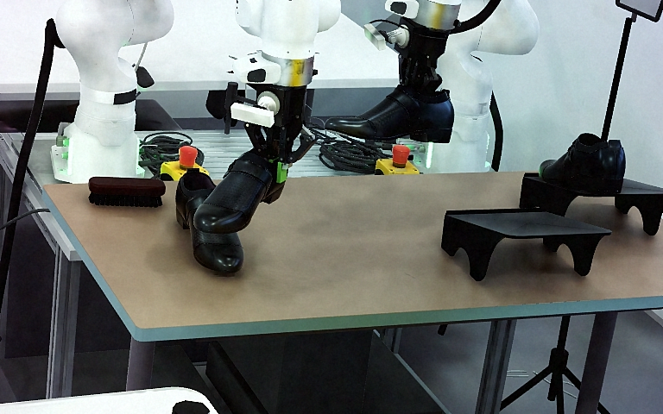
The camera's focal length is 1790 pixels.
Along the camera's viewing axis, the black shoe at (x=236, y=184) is 2.97 meters out.
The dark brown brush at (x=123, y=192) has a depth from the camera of 3.24 meters.
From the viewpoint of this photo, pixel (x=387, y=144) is 4.00 meters away.
